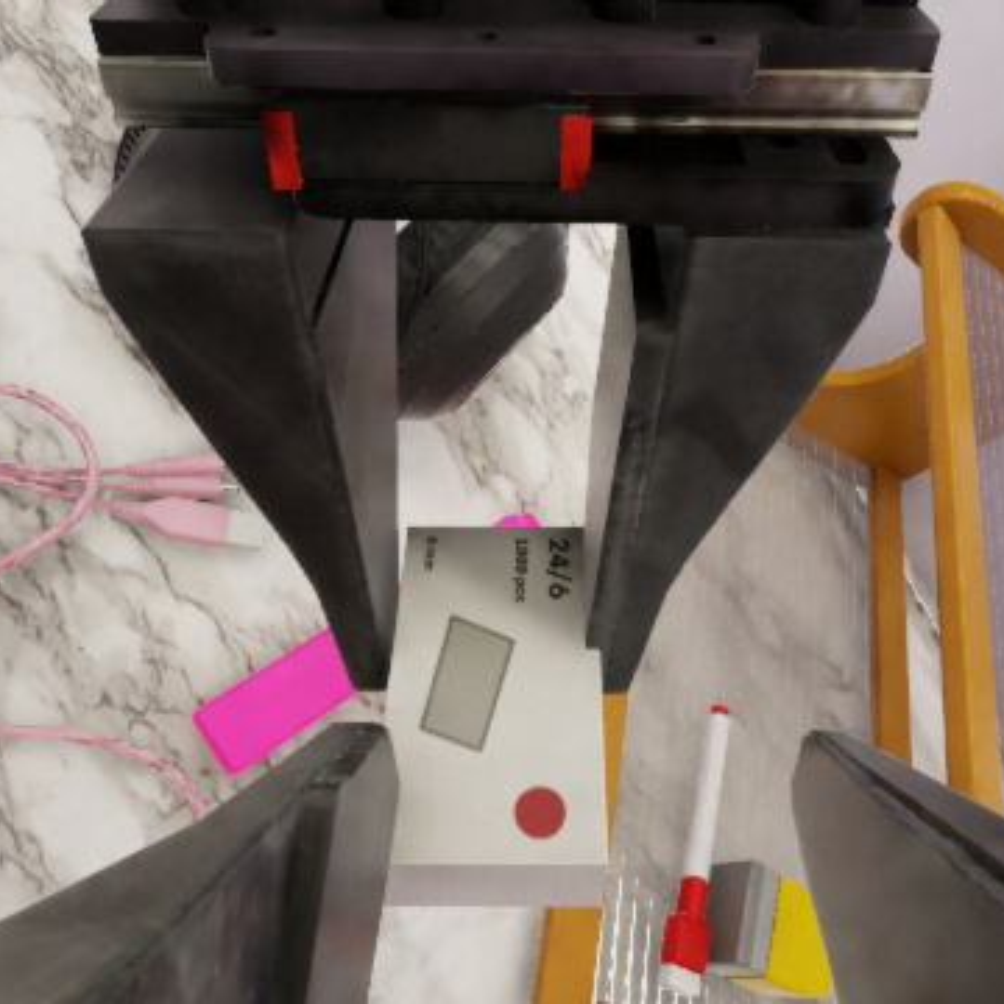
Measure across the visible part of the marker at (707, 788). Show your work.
True span ≈ 7.1 cm
Endpoints: (695, 877), (719, 706)
Span in pixels = √((719 − 695)² + (877 − 706)²) = 173 px
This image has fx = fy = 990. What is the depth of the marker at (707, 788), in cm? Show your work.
Depth = focal length × true span ÷ span in pixels = 990 × 7.1 ÷ 173 = 40.6 cm
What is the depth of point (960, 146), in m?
0.500
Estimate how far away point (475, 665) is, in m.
0.141
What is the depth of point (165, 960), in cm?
6.1
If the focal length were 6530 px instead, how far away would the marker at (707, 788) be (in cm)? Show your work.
Depth = focal length × true span ÷ span in pixels = 6530 × 7.1 ÷ 173 = 268.0 cm
